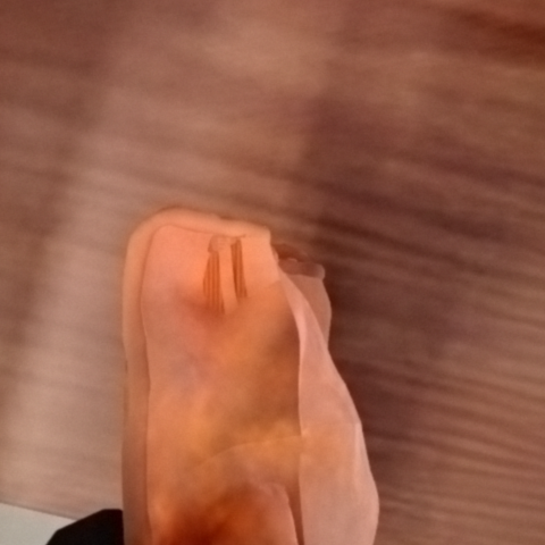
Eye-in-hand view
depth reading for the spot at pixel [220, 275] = 11 centimetres
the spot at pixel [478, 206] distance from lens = 18 centimetres
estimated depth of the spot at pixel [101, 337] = 19 centimetres
